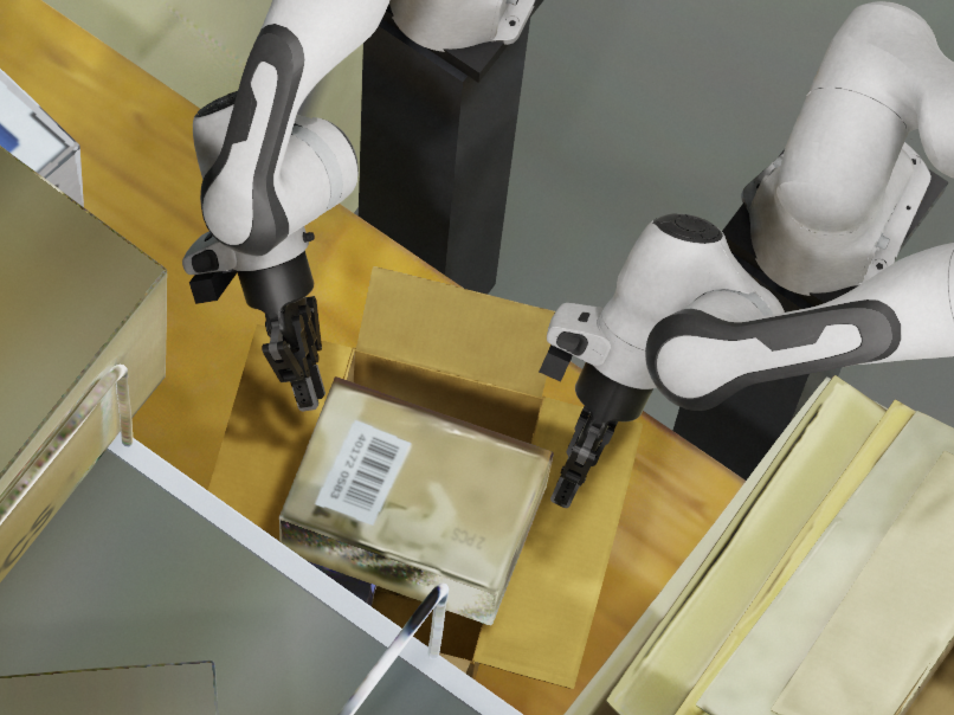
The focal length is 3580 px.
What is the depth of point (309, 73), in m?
3.487
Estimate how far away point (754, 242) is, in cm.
397.8
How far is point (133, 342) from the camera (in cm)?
324.4
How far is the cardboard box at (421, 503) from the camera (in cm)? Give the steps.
True span ≈ 24.8 cm
Edges: (301, 461), (525, 540)
Span in pixels = √((525 − 301)² + (540 − 461)²) = 238 px
Distance from the camera = focal length × true span / span in pixels = 3580 × 24.8 / 238 = 373.0 cm
